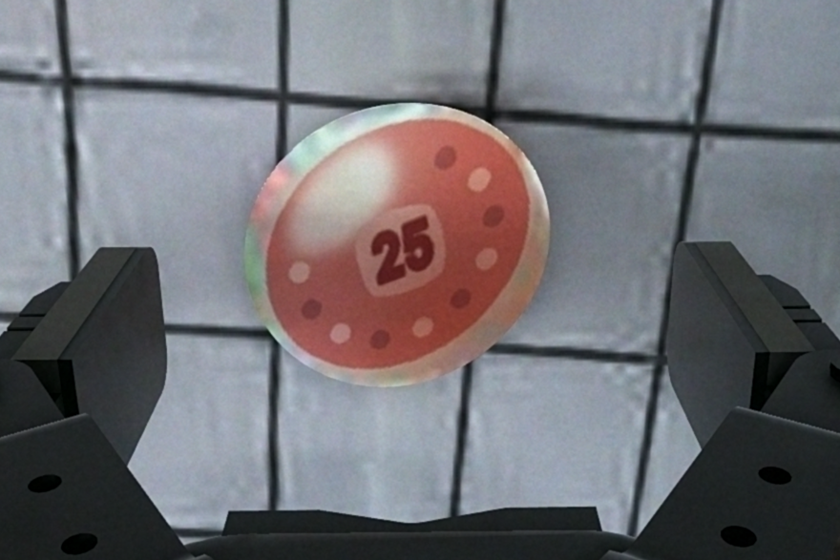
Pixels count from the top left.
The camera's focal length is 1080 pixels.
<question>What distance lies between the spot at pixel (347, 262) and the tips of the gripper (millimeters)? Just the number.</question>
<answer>22</answer>
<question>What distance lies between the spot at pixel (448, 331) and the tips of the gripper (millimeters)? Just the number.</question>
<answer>24</answer>
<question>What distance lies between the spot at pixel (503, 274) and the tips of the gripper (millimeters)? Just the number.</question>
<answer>24</answer>
